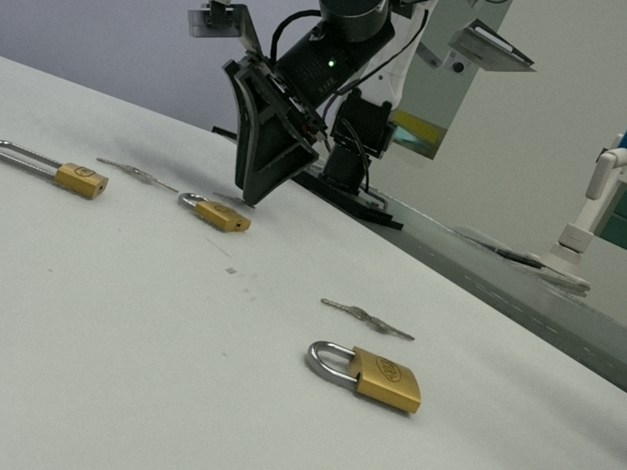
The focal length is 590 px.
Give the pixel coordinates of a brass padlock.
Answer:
[402,381]

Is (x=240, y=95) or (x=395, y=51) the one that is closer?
(x=240, y=95)

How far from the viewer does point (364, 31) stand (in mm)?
487

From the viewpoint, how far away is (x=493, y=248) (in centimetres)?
140.8

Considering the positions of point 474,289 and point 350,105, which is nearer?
point 474,289

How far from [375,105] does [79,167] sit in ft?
1.699

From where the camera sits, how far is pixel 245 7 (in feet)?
1.641

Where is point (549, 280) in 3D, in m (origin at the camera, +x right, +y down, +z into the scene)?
(0.551, 0.106, 1.381)

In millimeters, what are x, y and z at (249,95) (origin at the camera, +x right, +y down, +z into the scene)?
(-53, -117, 495)

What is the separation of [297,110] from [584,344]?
0.420m

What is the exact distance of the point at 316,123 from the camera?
21.74 inches

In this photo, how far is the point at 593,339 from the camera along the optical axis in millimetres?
758

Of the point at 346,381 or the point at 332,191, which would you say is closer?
the point at 346,381

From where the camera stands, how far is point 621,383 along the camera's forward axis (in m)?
0.563

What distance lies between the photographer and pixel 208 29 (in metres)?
0.500

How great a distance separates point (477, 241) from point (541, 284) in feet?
0.922

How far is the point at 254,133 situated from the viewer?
0.513 metres

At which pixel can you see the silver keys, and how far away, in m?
[358, 314], 0.392 m

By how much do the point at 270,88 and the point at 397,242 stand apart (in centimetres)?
35.0
